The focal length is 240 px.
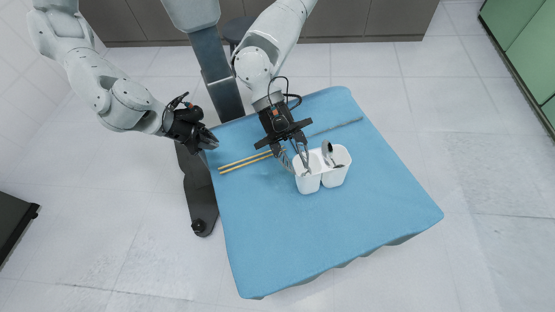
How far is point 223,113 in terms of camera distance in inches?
41.89

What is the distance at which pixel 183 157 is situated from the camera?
1.465 meters

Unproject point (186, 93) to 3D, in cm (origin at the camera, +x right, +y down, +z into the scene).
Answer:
(-21.3, -14.4, 56.4)

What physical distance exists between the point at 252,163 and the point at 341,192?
307 millimetres

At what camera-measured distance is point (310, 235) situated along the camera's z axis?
2.250 ft

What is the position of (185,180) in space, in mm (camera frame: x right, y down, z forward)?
(-524, 140, 1376)

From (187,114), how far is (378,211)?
1.923 feet

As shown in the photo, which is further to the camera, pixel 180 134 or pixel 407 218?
pixel 407 218

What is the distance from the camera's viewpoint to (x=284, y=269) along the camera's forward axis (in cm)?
64.4

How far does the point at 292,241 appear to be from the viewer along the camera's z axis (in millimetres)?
682

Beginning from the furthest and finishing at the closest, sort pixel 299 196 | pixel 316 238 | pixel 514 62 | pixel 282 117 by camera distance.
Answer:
pixel 514 62
pixel 299 196
pixel 316 238
pixel 282 117

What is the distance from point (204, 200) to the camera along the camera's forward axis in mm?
1298

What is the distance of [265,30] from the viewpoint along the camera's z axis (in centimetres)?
53.3

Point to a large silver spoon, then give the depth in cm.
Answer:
(326,150), 69.5 cm

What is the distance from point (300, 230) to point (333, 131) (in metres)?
0.379

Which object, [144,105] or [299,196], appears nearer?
[144,105]

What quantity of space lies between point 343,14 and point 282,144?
4.843ft

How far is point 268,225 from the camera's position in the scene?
0.713m
